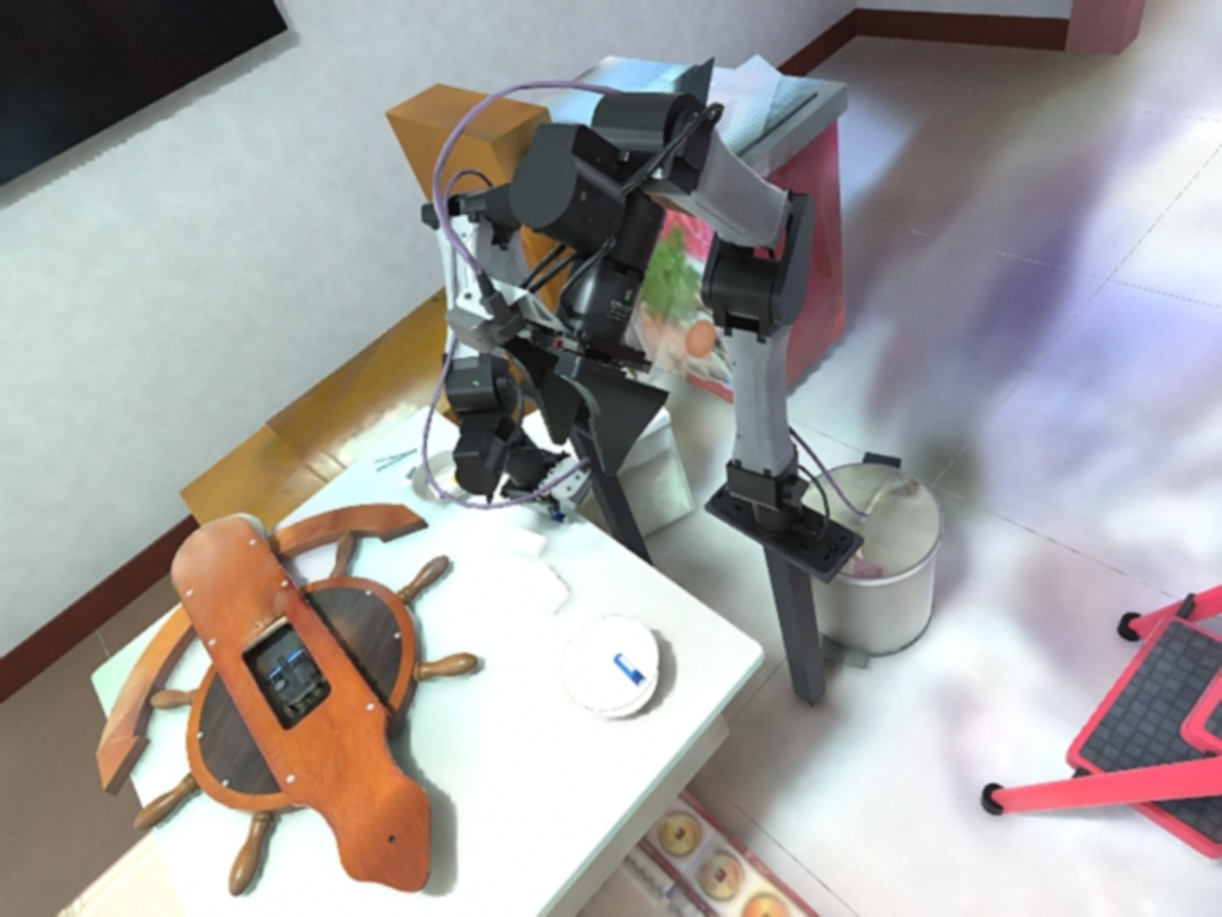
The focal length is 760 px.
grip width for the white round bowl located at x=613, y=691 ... 0.120 m
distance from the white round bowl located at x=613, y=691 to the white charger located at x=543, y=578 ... 0.195 m
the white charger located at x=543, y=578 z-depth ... 1.054 m
